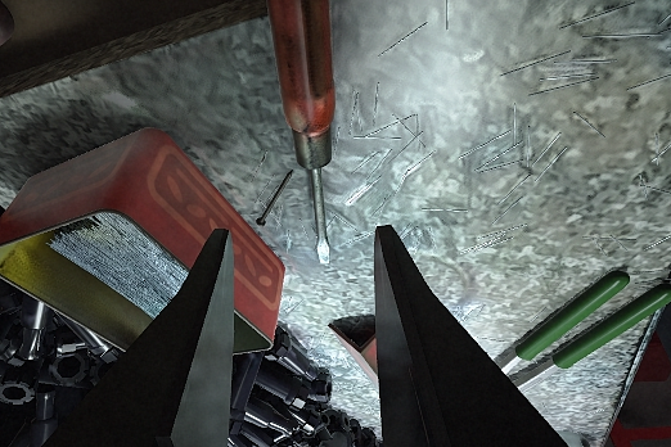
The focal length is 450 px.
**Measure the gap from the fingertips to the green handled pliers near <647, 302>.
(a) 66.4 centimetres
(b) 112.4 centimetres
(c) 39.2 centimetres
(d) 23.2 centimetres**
d

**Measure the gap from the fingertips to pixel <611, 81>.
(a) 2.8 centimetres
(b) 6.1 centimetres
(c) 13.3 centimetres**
c

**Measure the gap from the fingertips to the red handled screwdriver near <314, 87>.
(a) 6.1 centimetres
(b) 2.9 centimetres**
a

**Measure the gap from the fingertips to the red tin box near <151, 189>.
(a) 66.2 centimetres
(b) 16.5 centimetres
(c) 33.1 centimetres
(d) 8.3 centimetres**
d

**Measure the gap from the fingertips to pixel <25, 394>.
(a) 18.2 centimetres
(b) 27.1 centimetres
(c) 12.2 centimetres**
b

